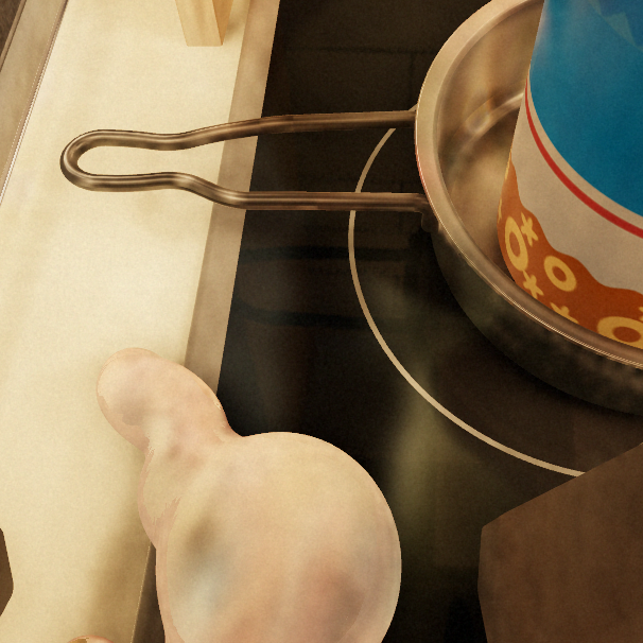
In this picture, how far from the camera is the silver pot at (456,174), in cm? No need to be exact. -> 18 cm.
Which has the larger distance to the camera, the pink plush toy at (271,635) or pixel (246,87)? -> Pixel (246,87).
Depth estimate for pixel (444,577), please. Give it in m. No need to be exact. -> 0.14 m.
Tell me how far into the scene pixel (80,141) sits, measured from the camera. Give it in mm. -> 165 mm.
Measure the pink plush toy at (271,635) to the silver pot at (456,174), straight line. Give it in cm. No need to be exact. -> 11 cm.
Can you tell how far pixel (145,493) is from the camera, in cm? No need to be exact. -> 13 cm.
